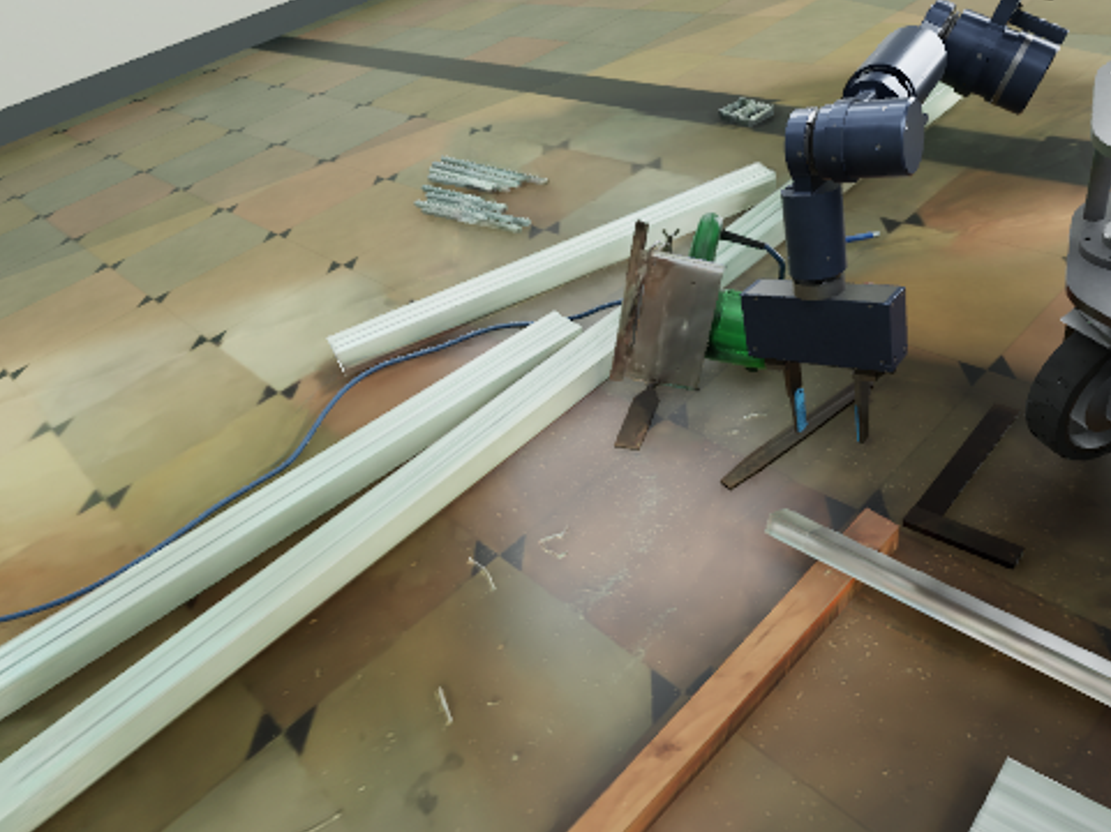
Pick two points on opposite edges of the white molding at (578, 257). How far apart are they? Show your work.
Physical size ~ 86.3 cm
Endpoints: (334, 357), (775, 177)
Size in pixels = sqrt((775 - 334)**2 + (357 - 177)**2) = 476 px
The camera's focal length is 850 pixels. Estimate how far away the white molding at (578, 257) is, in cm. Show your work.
Depth = focal length * physical size / size in pixels = 850 * 86.3 / 476 = 154.1 cm
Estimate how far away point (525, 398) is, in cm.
120.4
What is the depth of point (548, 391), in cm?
120.6
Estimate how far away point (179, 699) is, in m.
0.939
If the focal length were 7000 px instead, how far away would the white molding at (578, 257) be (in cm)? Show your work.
Depth = focal length * physical size / size in pixels = 7000 * 86.3 / 476 = 1269.1 cm
